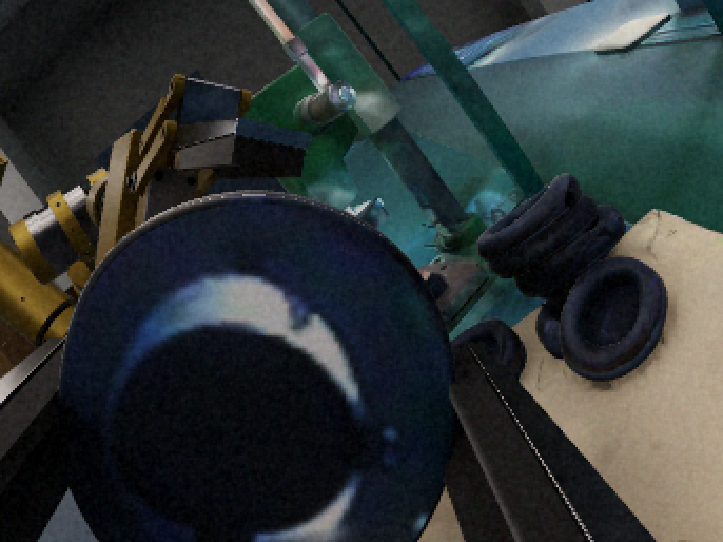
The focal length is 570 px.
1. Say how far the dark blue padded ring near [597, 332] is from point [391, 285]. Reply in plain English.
Approximately 13.3 inches.
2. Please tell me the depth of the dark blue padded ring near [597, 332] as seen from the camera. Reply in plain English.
Its depth is about 15.4 inches.
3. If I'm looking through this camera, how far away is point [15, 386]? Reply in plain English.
About 3.6 inches from the camera.
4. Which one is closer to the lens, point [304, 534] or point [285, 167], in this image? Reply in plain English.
Point [304, 534], by the look of it.
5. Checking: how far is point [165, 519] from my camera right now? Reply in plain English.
Maybe 3.9 inches.
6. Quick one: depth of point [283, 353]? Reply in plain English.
3.9 inches, roughly.
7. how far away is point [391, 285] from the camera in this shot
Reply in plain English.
4.0 inches from the camera.
